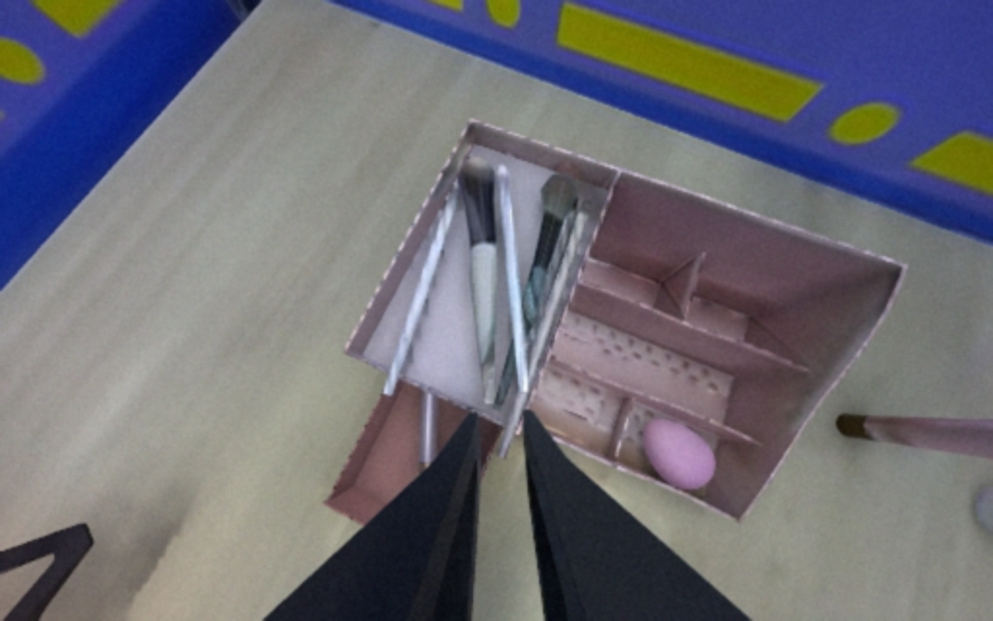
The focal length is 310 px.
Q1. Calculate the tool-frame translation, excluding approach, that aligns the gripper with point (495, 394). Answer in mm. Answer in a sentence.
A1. To center point (495, 394) on the tool axis, the gripper moves 2 mm left and 34 mm down.

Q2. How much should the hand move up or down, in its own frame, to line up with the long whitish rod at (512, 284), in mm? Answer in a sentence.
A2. From the hand camera's perspective, the long whitish rod at (512, 284) is offset from the gripper centerline by 24 mm up.

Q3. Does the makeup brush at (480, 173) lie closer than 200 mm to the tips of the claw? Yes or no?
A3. Yes

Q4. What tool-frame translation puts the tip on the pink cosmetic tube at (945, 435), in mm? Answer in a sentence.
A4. To land the fingertips on the pink cosmetic tube at (945, 435), translate the gripper 271 mm right, 66 mm down and 61 mm forward.

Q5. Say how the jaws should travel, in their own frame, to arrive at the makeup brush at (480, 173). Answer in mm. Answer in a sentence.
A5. The TCP reaches the makeup brush at (480, 173) after a tool-frame translation of 12 mm left, 80 mm up and 121 mm forward.

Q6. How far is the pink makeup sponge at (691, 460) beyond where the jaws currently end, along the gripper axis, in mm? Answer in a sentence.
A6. Looking down the gripper's axis, the fingertips are behind the pink makeup sponge at (691, 460) by 70 mm.

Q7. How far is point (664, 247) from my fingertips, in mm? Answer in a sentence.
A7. Measured at the fingertips, my distance to point (664, 247) is 201 mm.

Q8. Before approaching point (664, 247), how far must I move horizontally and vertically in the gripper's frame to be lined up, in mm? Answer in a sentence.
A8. To line the gripper up with point (664, 247) in its own frame, it should move 126 mm right and 29 mm up.

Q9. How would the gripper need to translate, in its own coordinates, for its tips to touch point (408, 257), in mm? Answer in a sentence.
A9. To land the fingertips on point (408, 257), translate the gripper 55 mm left, 34 mm up and 103 mm forward.

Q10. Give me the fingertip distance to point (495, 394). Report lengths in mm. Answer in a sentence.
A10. Distance from the claw tips to point (495, 394) is estimated at 68 mm.

